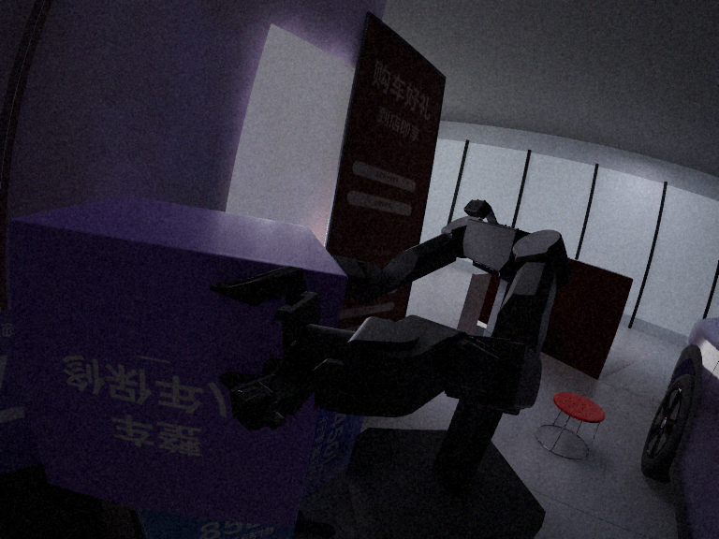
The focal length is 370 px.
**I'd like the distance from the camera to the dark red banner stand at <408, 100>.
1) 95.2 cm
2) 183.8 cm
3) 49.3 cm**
2

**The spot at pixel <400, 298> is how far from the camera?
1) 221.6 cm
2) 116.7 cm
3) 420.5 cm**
1

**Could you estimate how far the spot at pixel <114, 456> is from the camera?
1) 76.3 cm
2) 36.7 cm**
2

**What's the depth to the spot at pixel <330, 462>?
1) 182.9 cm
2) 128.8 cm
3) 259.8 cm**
2

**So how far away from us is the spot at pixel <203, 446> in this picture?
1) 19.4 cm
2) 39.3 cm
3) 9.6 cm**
2

